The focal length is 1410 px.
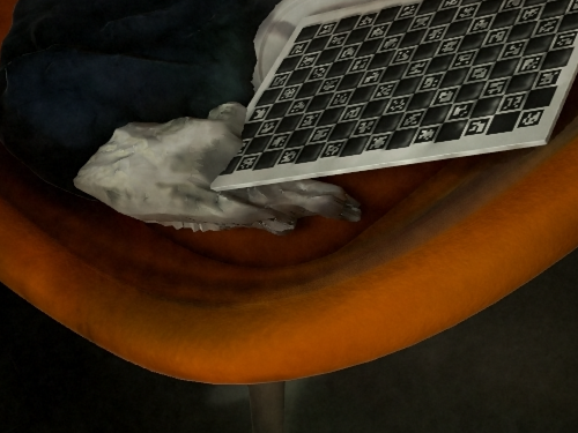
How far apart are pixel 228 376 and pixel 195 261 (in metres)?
0.348

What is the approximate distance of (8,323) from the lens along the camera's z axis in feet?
5.144

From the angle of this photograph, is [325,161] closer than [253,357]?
No

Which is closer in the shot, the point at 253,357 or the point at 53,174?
the point at 253,357

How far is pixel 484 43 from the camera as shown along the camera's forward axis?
100.3 centimetres

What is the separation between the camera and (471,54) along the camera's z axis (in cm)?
100.2

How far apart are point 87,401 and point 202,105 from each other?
0.540 metres

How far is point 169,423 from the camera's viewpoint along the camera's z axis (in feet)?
5.005

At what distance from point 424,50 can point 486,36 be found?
0.171 feet

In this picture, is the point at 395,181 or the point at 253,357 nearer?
the point at 253,357

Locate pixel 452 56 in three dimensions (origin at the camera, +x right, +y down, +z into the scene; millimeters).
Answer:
(118, -116, 1014)

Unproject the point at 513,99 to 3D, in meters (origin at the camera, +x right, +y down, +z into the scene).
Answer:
(0.149, -0.077, 0.932)

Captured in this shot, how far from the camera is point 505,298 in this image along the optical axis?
5.066 feet

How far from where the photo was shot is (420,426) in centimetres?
150.9

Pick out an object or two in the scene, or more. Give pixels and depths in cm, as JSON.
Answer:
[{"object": "white cloth", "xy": [147, 170], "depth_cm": 103.4}, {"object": "calibration board", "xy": [343, 90], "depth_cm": 106.1}]

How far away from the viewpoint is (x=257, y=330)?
0.769 m

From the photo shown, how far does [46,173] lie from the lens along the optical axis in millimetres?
1066

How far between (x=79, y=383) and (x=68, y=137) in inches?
21.35
